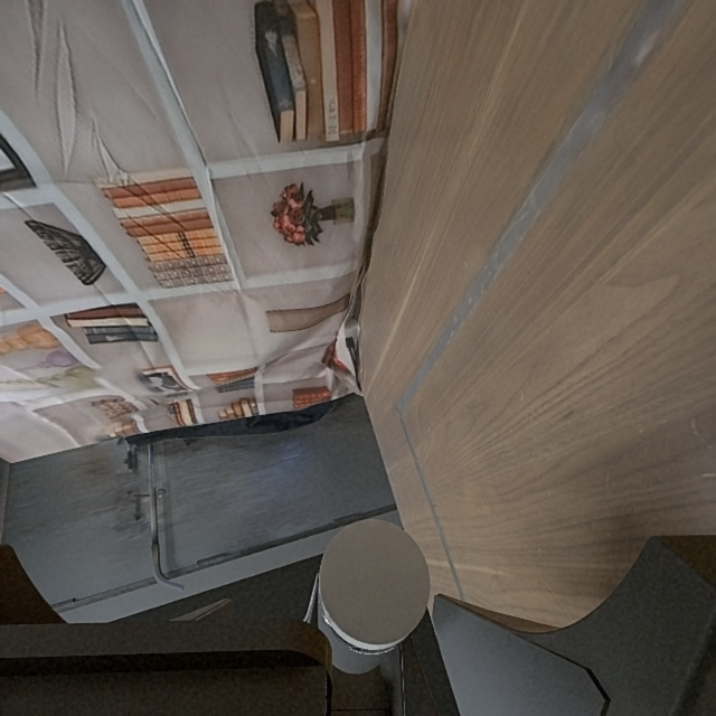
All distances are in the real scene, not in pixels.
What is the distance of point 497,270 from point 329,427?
183.5 centimetres

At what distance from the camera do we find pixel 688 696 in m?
0.046

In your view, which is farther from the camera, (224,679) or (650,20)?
(650,20)

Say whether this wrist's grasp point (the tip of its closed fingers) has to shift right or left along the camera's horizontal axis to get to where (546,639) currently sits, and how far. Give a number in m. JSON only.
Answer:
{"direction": "right", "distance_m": 0.046}

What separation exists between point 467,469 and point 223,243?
441 millimetres

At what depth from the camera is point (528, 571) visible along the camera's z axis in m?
0.358

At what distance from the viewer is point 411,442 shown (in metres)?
0.614

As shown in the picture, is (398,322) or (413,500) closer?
(398,322)

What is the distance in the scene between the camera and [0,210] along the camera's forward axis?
41.8 centimetres

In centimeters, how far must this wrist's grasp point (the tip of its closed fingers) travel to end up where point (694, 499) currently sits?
19.5

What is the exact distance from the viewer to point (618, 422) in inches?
9.14

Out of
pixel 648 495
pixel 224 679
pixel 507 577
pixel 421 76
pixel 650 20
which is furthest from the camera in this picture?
pixel 507 577

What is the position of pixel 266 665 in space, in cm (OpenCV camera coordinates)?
(-0.8, 2.8, 3.4)

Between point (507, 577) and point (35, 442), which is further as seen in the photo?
point (35, 442)

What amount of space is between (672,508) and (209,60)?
1.651ft

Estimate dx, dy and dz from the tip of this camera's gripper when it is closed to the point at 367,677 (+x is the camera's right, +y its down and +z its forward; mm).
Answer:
(15, 103, 90)

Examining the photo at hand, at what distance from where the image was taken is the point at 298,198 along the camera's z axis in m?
0.497

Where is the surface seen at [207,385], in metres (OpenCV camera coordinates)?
(-0.333, 0.061, 0.826)

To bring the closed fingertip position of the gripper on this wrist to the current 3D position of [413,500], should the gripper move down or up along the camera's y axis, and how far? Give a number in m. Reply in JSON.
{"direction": "down", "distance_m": 0.160}

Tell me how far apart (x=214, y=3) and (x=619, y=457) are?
475 millimetres

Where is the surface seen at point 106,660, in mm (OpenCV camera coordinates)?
(-22, 27, 33)

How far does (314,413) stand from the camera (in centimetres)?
197.7

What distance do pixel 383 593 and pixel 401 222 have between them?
449 mm

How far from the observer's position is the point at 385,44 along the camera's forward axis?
0.386 metres

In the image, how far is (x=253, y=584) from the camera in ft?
5.416

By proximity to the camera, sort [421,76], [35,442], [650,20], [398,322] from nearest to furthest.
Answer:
[650,20] → [421,76] → [398,322] → [35,442]

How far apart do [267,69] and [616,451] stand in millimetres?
448
